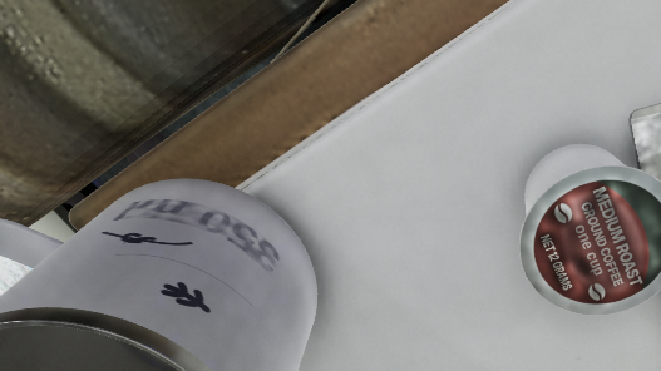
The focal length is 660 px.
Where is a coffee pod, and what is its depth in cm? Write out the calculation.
Pixel: (581, 222)
Edges: (557, 307), (632, 167)
Size in pixels = √((632 − 557)² + (307 − 167)²) = 159 px
Real size ≈ 4.9 cm
Depth = focal length × real size ÷ size in pixels = 660 × 4.9 ÷ 159 = 20.3 cm
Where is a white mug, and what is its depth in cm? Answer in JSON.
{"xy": [187, 300], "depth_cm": 17.1}
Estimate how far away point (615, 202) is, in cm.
19.3
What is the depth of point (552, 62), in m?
0.22
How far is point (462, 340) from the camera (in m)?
0.27
